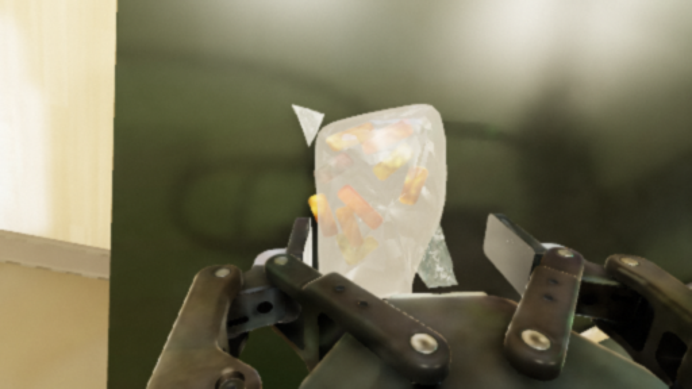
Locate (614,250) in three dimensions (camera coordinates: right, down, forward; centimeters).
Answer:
(20.9, 4.4, 25.4)

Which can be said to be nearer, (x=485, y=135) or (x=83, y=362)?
(x=485, y=135)

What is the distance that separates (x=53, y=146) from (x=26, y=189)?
0.532 ft

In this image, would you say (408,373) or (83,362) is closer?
(408,373)

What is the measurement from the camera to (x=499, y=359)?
2.99 inches

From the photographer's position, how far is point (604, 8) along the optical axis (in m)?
0.194

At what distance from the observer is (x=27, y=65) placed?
808 millimetres

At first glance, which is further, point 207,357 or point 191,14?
point 191,14

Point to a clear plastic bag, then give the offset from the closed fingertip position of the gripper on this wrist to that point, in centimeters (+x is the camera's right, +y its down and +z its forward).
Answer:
[384,201], offset (-0.2, -1.0, 2.4)

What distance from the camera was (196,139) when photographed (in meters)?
0.207

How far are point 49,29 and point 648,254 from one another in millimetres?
1174

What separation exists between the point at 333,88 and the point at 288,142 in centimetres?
4.4

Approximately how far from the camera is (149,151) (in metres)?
0.208

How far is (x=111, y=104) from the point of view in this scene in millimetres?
850

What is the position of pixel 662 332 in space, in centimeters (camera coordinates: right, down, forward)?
(9.1, 4.0, 9.4)

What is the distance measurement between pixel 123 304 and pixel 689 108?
1.385 feet

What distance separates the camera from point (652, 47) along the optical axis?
203 mm

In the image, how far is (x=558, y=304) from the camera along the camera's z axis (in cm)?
8.4
